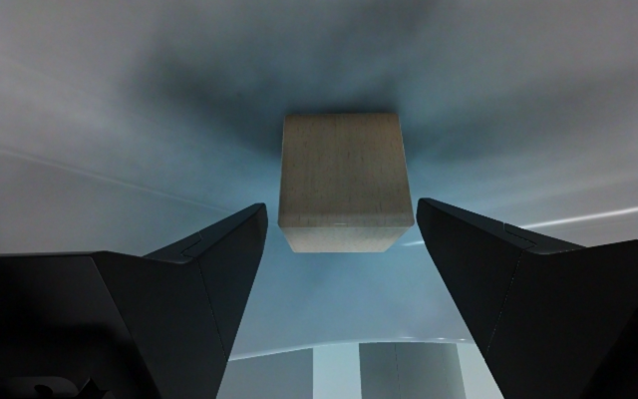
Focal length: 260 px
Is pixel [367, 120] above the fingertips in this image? Yes.
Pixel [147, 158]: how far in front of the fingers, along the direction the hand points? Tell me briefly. Roughly 1.6 cm.
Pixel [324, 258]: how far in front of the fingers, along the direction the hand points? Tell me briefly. Roughly 7.2 cm.
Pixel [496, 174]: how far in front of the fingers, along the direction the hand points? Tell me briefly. Roughly 4.3 cm.
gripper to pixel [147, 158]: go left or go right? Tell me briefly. That's left.
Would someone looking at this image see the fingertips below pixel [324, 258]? No.
